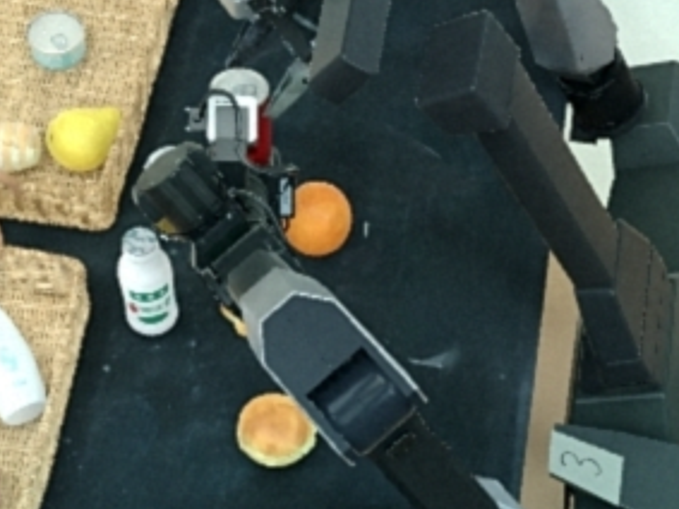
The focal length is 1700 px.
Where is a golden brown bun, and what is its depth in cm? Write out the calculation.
Pixel: (257, 430)
Opposite edges: (249, 403), (297, 460)
Size in the image = √((297 - 249)² + (460 - 403)²) = 75 px
Actual size ≈ 7.2 cm
Depth = focal length × actual size / size in the image = 1700 × 7.2 / 75 = 163.2 cm
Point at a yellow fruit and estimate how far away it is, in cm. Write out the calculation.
Pixel: (89, 140)
Opposite edges: (83, 108), (83, 170)
Size in the image = 170 - 108 = 62 px
Actual size ≈ 6.4 cm
Depth = focal length × actual size / size in the image = 1700 × 6.4 / 62 = 175.5 cm
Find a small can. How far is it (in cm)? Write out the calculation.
Pixel: (56, 37)
Opposite edges: (52, 10), (59, 70)
Size in the image = √((59 - 52)² + (70 - 10)²) = 60 px
Actual size ≈ 6.9 cm
Depth = focal length × actual size / size in the image = 1700 × 6.9 / 60 = 195.5 cm
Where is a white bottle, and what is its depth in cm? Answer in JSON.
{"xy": [3, 344], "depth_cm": 163.8}
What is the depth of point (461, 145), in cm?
188.6
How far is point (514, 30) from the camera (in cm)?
198.2
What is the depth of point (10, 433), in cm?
163.6
